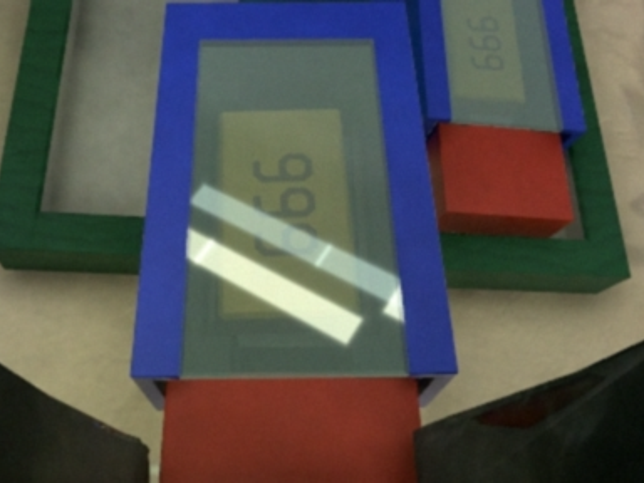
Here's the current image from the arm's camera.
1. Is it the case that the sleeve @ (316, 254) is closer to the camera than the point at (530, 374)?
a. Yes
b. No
a
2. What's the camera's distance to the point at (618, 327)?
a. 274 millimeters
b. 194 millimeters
b
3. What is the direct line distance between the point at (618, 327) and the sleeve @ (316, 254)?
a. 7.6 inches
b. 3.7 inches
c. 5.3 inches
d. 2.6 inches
c
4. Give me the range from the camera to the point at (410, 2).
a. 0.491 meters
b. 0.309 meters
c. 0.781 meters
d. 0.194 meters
d
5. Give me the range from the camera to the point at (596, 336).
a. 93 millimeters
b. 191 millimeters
b
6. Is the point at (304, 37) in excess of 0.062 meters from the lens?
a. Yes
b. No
a
